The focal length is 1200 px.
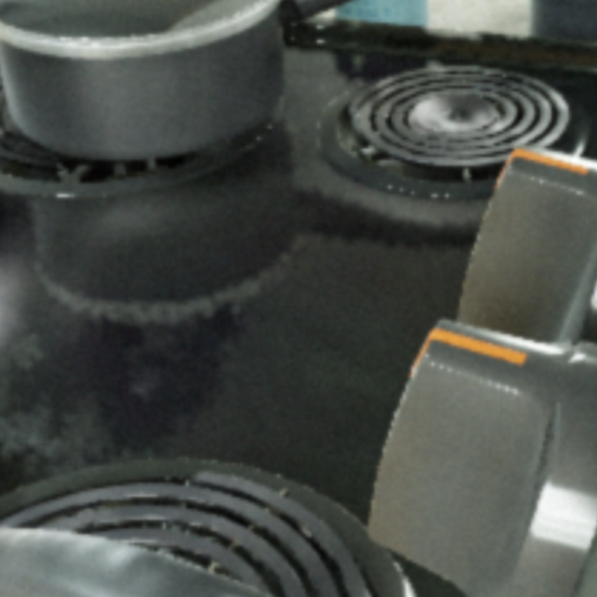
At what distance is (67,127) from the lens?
2.449ft

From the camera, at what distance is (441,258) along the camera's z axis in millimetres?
672

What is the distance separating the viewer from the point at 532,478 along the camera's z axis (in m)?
0.190

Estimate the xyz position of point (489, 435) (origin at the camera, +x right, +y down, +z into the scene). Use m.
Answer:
(0.032, 0.023, 0.200)

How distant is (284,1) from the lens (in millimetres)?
769

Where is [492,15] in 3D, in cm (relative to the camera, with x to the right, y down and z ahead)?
(17.8, -26.0, 107.9)

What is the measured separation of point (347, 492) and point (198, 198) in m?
0.271

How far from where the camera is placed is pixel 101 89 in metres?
0.723

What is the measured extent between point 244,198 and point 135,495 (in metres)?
0.264

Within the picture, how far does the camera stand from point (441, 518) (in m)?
0.215

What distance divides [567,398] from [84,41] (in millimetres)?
562

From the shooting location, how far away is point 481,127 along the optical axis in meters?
0.768

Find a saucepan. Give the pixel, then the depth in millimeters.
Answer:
(169, 107), 733 millimeters

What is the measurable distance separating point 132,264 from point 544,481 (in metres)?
0.523

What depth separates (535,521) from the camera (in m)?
0.186
